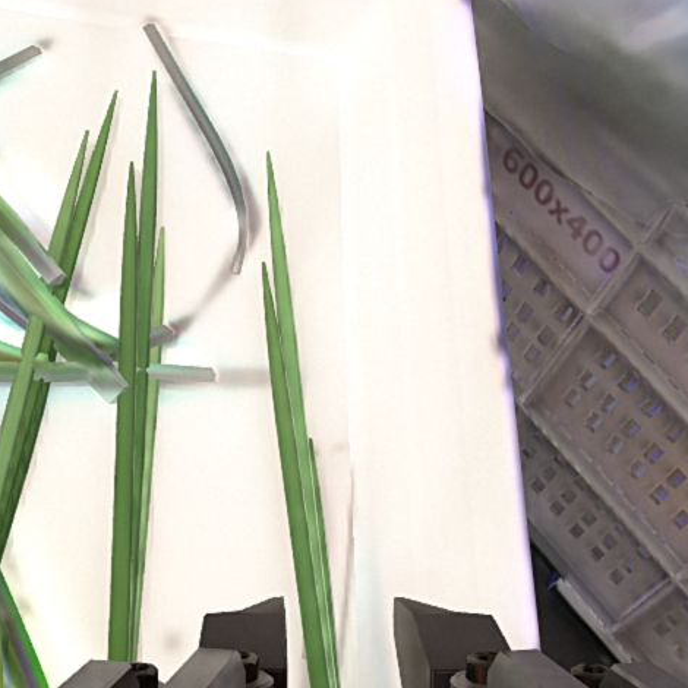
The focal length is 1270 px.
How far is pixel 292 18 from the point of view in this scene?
0.371 metres

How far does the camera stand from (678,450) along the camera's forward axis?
0.613 m

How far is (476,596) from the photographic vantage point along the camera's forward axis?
26.7cm

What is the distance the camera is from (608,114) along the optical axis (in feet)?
1.689

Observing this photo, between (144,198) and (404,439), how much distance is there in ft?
0.320

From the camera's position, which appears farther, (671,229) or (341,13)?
(671,229)

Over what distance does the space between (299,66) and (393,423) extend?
0.129 metres

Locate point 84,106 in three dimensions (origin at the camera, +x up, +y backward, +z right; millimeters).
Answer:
(65, -345, -71)

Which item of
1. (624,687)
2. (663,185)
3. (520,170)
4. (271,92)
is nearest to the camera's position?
(624,687)

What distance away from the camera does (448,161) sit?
33.3cm

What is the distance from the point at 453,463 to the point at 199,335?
7.3 centimetres

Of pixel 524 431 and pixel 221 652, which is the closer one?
pixel 221 652

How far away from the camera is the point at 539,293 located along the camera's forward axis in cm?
67.2

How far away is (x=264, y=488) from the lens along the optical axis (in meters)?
0.294

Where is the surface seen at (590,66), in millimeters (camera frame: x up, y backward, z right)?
(108, -503, 96)

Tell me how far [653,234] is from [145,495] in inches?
13.47

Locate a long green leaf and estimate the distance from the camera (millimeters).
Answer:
(284,347), 314 millimeters

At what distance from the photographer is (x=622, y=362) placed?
616 millimetres
